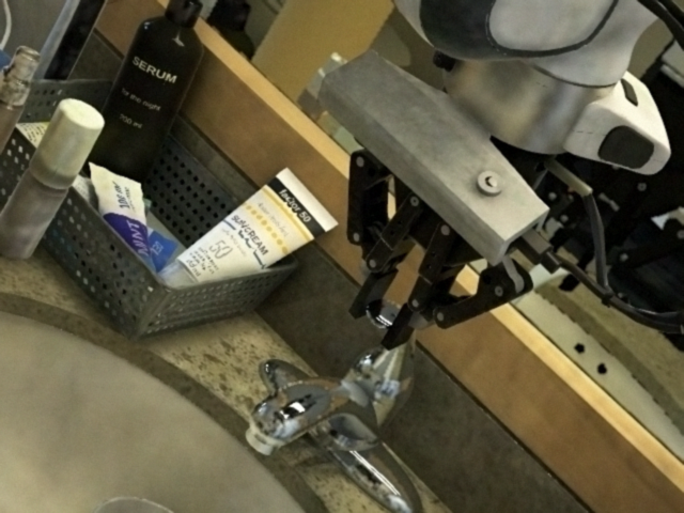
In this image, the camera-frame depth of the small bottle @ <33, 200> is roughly 939 mm.
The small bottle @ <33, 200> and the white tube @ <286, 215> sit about 188 mm from each other.
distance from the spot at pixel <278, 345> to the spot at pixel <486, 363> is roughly 170 mm
